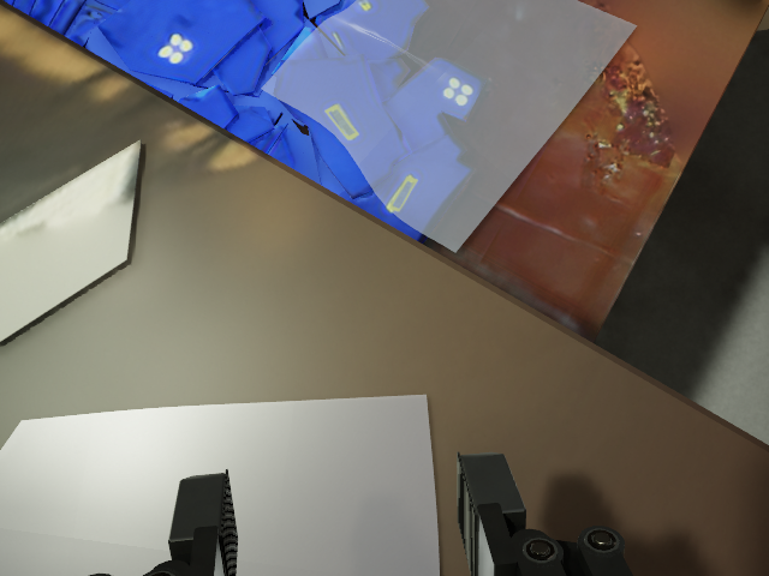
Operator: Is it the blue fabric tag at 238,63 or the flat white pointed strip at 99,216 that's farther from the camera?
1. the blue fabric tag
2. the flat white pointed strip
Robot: 1
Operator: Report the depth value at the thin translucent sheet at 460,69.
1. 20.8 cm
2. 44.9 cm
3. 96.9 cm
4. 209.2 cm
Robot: 2
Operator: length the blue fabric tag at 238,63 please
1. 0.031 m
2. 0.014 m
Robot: 1
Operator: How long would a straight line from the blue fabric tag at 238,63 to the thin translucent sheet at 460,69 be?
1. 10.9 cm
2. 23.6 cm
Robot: 1
